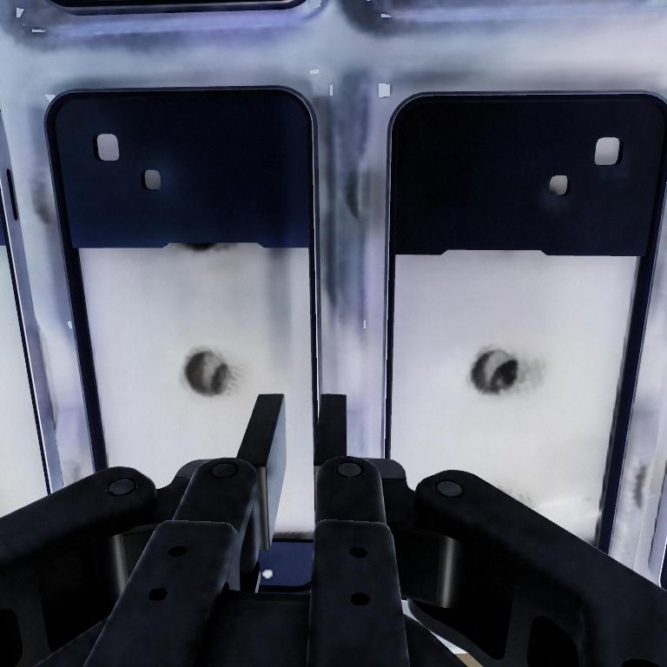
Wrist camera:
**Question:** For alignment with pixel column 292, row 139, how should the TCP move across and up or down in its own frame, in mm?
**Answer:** Left by 4 mm, up by 73 mm

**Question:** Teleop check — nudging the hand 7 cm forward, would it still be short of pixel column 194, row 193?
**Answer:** No

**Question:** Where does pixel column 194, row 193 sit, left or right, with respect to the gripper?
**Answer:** Left

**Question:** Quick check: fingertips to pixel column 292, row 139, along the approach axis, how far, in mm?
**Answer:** 30 mm

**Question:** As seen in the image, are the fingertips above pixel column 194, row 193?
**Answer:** No

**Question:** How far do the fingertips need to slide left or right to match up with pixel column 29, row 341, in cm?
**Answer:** Left by 9 cm

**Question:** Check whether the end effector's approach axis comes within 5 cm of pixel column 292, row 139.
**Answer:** No

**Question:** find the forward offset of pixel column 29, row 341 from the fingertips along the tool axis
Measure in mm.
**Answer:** 30 mm

